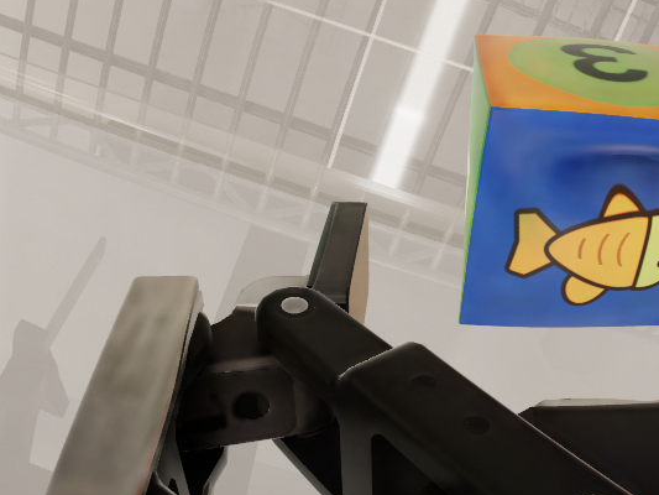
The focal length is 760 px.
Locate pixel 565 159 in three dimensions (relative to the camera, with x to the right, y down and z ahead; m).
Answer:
(0.067, -0.025, 0.206)

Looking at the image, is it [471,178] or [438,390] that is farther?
[471,178]

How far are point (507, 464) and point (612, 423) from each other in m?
0.021

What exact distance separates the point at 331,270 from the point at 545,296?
4.75 inches

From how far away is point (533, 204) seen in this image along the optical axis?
0.686 feet

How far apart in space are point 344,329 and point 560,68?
0.473 feet

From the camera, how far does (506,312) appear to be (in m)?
0.241

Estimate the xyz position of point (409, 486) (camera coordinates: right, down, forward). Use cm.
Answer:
(1.0, 3.3, 10.1)

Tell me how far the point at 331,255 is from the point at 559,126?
0.318ft

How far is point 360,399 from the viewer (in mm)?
92

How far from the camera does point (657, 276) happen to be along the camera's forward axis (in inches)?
8.55

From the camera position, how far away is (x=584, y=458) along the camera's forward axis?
0.278ft

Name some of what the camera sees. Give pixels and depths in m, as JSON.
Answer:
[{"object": "colorful toy cube", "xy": [636, 142], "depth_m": 0.199}]

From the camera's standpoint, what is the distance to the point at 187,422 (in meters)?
0.113

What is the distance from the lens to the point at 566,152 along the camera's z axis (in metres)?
0.204

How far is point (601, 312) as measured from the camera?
0.231m
